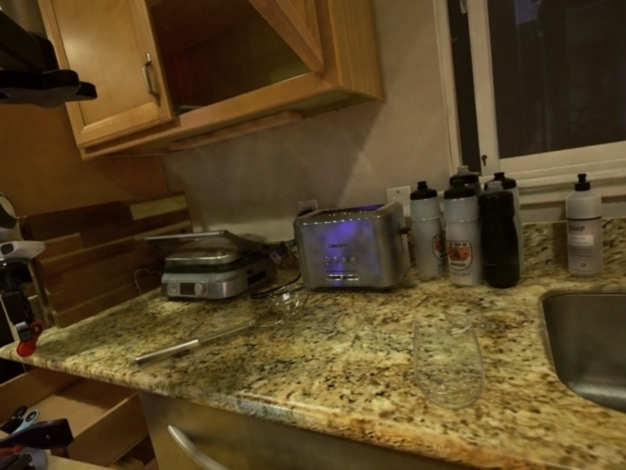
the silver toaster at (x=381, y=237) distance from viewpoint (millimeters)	824
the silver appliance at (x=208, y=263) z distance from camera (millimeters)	1017
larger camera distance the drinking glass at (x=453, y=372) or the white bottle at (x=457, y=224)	white bottle
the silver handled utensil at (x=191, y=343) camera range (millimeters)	728
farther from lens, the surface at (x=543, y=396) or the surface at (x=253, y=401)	surface at (x=253, y=401)
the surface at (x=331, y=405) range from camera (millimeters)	487
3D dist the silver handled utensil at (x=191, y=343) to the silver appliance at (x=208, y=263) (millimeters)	324
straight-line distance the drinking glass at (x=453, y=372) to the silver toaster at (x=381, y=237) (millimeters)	438
